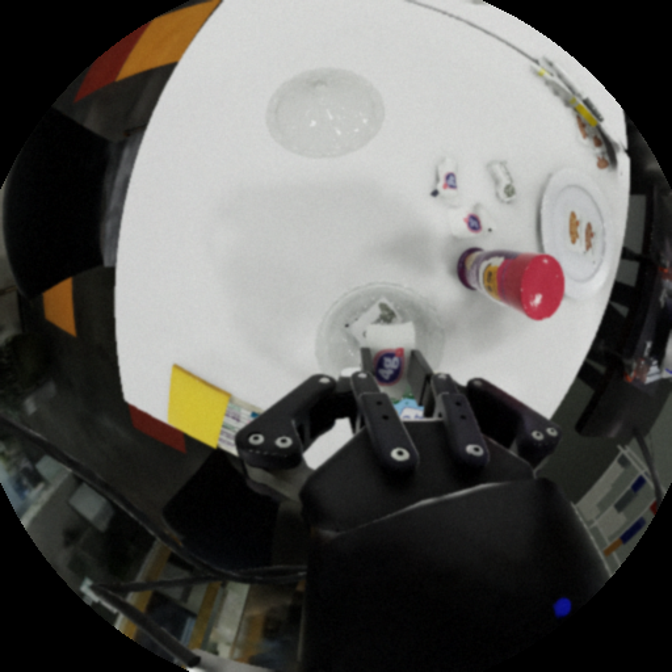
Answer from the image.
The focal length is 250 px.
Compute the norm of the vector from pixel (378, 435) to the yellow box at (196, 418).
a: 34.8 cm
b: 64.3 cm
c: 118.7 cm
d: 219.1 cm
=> a
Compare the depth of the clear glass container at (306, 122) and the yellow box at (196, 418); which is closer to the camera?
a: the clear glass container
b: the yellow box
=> a
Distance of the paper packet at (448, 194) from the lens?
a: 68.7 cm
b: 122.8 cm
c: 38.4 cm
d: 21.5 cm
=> d
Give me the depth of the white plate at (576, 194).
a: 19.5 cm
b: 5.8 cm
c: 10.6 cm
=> a
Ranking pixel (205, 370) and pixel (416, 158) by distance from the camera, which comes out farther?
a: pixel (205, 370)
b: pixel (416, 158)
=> a
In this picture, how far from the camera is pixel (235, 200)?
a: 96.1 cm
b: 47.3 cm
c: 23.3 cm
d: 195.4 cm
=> c
